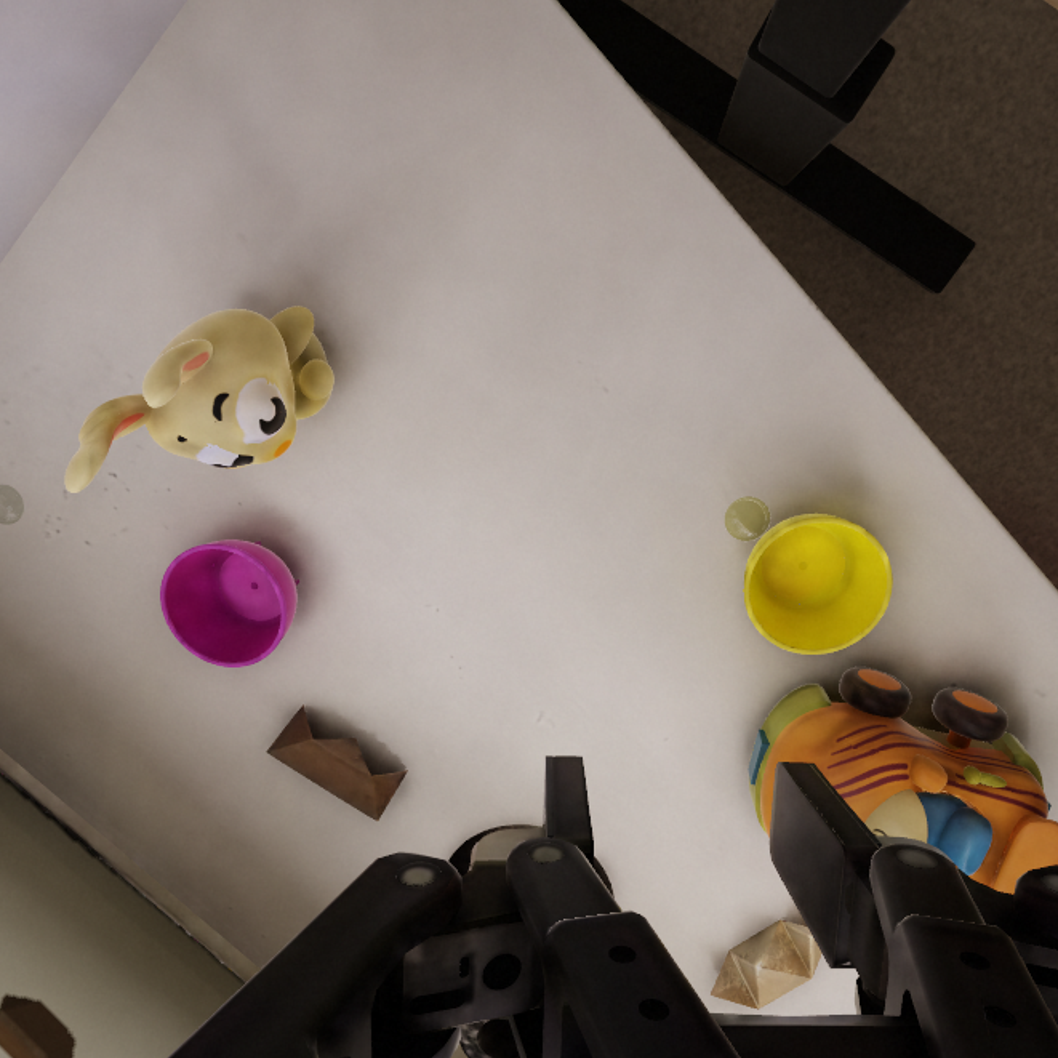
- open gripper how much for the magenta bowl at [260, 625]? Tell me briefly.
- My estimate is 5.8 centimeters.
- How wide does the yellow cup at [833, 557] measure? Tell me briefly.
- Looks like 5.8 centimeters.
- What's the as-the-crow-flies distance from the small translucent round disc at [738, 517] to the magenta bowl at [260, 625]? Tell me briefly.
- I get 23.4 centimeters.
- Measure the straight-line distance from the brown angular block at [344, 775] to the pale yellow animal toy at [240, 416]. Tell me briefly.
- Roughly 19.3 centimeters in a straight line.
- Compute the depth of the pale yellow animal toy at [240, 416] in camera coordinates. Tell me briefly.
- About 27.9 centimeters from the camera.
